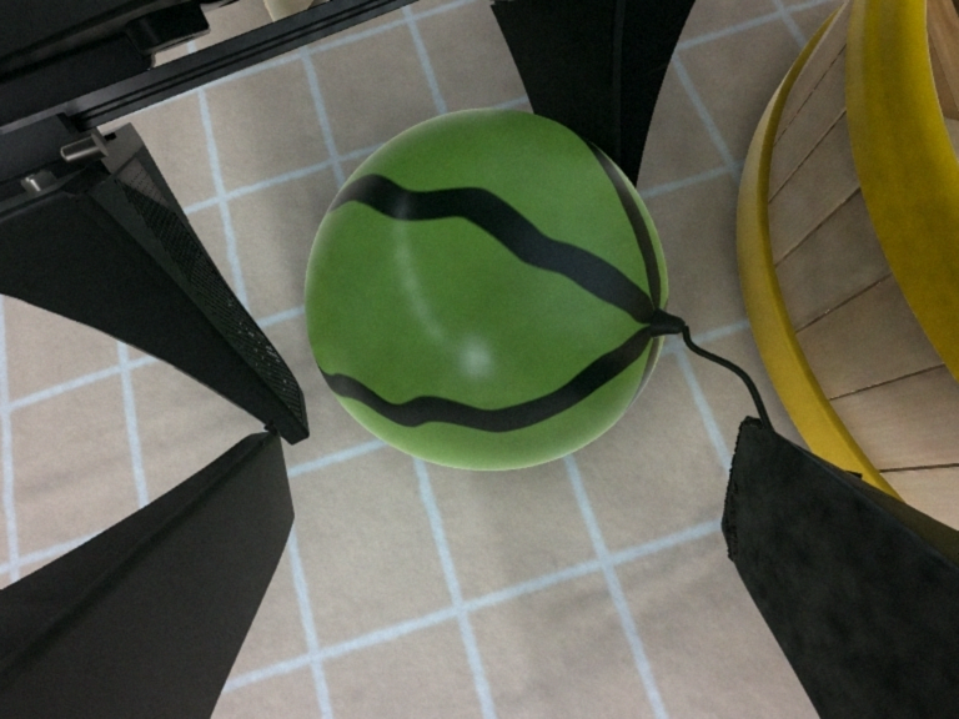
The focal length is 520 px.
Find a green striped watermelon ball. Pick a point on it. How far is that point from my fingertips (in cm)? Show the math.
Where the fingertips would meet: pixel (511, 474), depth: about 9.5 cm
Green striped watermelon ball: pixel (557, 275), depth: about 7.7 cm
Ahead = object depth - fingertip depth = 7.7 - 9.5 = -1.8 cm
Right of the fingertips: about 0.6 cm
Down from the fingertips: about -3.4 cm
Straight-line distance = sqrt(ahead^2 + right^2 + down^2) = sqrt((-1.8)^2 + 0.6^2 + (-3.4)^2) = 3.9 cm
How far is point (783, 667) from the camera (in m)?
0.123
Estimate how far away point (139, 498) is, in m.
0.147
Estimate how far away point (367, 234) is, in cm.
8.1
